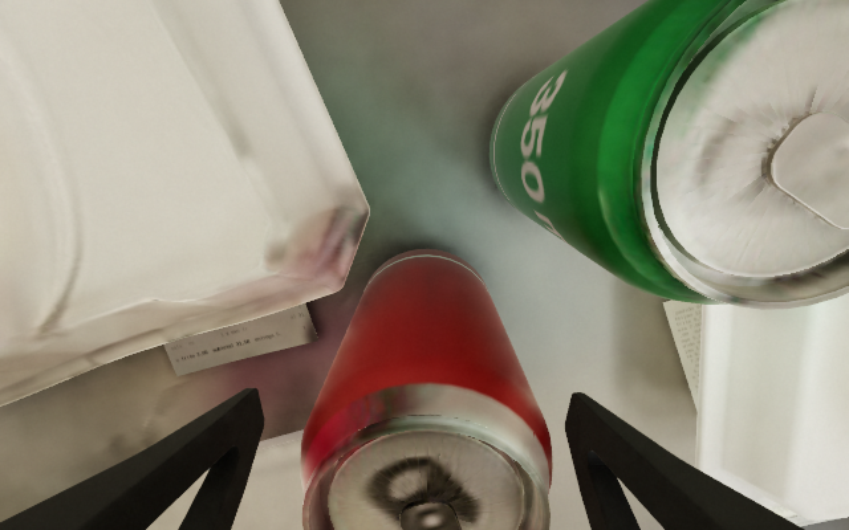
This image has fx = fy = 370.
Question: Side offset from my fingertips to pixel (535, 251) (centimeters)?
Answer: Looks like 5.9 cm right.

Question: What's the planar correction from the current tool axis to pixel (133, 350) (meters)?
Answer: Move the gripper 0.115 m left and 0.013 m down.

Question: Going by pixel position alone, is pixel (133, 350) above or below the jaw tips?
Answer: In the image, pixel (133, 350) is above the jaw tips.

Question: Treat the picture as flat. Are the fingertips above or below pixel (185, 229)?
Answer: In the picture, the fingertips are below pixel (185, 229).

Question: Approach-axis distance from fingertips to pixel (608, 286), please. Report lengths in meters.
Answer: Roughly 0.093 m.

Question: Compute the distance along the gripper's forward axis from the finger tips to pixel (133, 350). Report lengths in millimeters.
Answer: It's 42 mm.

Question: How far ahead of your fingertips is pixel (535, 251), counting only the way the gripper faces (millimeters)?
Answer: About 95 mm.

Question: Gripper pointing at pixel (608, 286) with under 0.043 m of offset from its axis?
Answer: no

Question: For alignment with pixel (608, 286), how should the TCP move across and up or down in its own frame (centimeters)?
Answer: The sideways and vertical offset from the gripper's axis to pixel (608, 286) is 9.9 cm right and 1.0 cm down.

